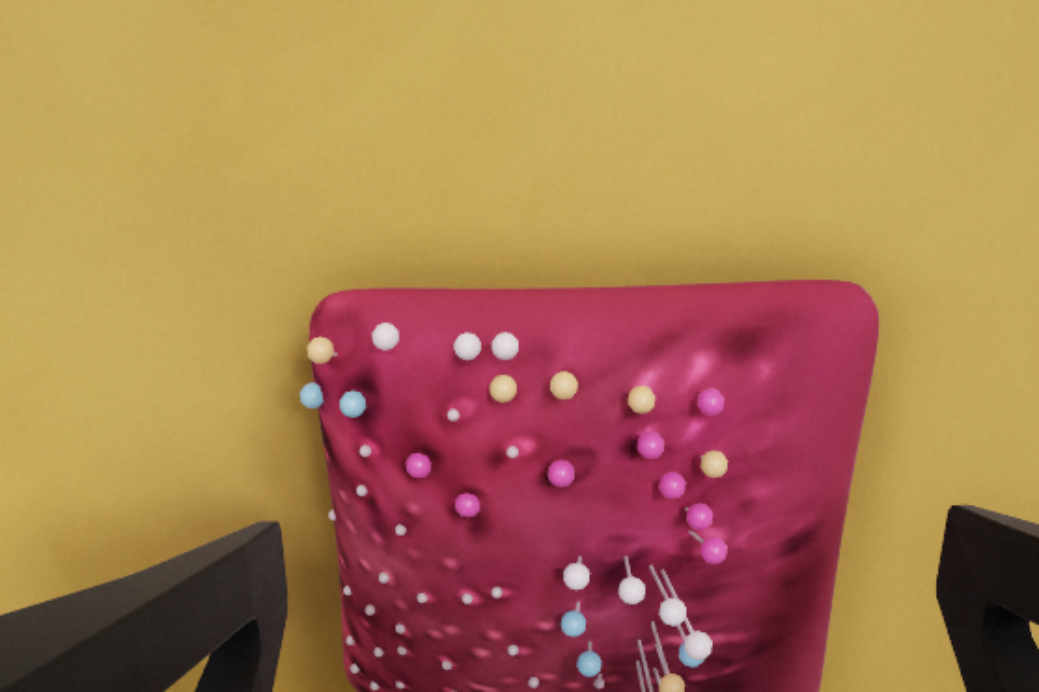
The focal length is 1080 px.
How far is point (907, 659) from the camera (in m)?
0.222
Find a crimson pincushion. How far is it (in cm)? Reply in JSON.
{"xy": [642, 547], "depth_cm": 15.4}
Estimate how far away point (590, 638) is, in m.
0.164
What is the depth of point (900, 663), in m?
0.222
